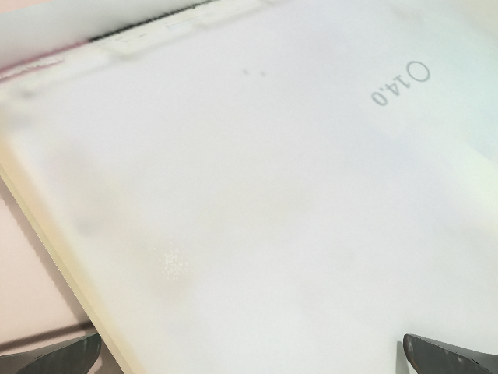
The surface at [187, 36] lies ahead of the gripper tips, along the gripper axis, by 3 cm.
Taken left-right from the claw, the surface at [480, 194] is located 11 cm right.
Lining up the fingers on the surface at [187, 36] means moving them 3 cm left and 13 cm up.
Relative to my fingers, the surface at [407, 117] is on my right.
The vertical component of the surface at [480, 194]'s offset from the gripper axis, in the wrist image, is 5 cm up.
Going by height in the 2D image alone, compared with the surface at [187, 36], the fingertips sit lower.
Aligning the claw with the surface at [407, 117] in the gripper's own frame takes 8 cm right and 9 cm up.
